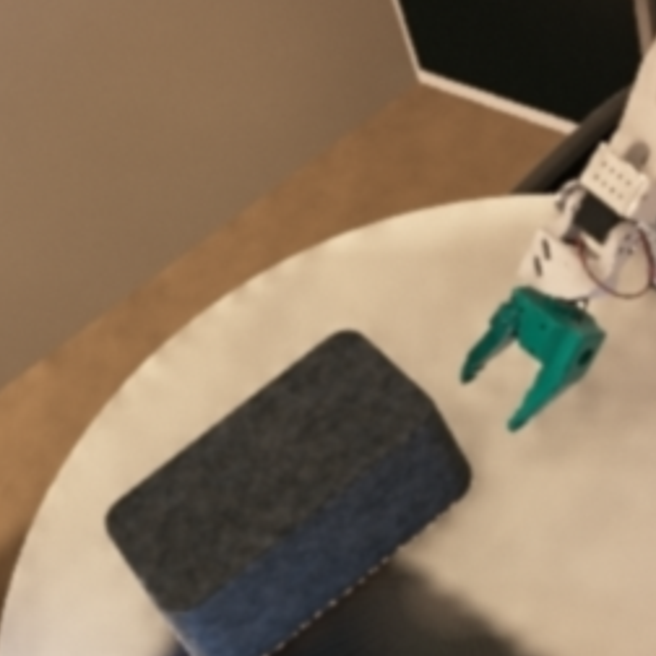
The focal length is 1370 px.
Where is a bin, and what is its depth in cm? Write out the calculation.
Position in the image: (272, 480)
Edge pixels: (156, 606), (426, 395)
Size in pixels = sqrt((426 - 156)^2 + (606 - 395)^2) = 343 px
Physical size: about 23.5 cm
Distance = focal length * physical size / size in pixels = 1370 * 23.5 / 343 = 93.9 cm
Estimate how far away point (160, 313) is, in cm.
225.7
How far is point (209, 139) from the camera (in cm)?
220.2
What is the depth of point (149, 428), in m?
1.142
